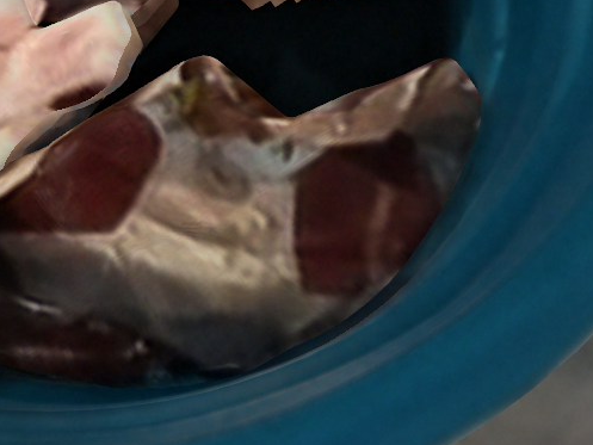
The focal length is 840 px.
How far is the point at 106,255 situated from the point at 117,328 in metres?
0.024

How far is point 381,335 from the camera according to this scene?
22.8 centimetres

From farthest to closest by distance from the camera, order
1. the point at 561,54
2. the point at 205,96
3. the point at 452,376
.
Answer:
the point at 205,96
the point at 561,54
the point at 452,376

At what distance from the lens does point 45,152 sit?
286 mm

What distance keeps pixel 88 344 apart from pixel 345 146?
0.358 feet

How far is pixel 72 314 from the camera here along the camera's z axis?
0.279 metres

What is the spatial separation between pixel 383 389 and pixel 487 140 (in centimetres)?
14.0

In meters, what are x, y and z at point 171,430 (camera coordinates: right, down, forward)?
(-0.030, 0.050, 0.203)

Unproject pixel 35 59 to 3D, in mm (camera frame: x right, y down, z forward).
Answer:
(-87, -55, 276)

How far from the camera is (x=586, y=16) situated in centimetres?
26.2

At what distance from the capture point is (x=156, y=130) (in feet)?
0.935

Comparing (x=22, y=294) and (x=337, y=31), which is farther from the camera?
(x=337, y=31)

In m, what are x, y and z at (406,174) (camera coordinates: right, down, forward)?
(0.038, -0.016, 0.292)

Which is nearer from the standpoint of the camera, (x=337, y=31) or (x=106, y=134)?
(x=106, y=134)

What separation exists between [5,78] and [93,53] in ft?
0.106

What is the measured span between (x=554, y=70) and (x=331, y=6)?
0.112 meters

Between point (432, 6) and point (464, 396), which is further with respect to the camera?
point (432, 6)

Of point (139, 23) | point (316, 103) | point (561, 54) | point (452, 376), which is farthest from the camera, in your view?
point (316, 103)

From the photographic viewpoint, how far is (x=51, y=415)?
229mm

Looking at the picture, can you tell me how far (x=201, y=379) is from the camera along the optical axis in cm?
27.2

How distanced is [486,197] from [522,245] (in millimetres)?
44

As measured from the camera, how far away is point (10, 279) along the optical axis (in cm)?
27.8

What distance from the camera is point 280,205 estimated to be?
285mm
